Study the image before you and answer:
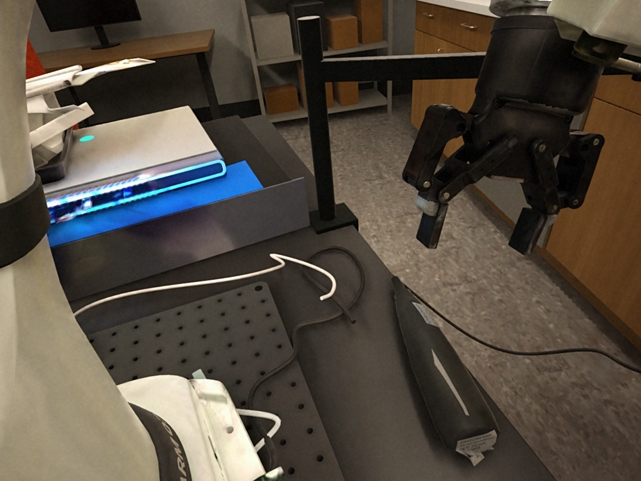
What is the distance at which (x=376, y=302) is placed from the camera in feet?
1.575

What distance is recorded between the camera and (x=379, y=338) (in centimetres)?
43.5

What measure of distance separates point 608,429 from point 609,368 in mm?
215

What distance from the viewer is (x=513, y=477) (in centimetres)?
31.3

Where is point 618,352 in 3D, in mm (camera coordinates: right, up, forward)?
(950, -359, 1233)

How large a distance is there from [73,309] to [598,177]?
1377 mm

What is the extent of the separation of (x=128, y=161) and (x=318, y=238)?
1.019ft

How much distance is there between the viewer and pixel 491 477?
31.4cm

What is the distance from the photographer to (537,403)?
3.701 feet

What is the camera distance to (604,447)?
3.336 ft

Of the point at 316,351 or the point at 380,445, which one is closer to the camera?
the point at 380,445

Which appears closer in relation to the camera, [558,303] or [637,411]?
[637,411]

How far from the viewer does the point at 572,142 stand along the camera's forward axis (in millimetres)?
294

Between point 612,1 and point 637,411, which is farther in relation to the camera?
point 637,411

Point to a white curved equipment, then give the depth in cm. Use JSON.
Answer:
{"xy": [54, 121], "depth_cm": 54.6}

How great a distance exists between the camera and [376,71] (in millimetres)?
472

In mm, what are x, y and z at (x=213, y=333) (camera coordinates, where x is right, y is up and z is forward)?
(-124, -108, 447)

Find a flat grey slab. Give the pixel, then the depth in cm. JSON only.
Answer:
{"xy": [168, 155], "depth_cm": 59.3}

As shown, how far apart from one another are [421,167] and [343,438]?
249mm
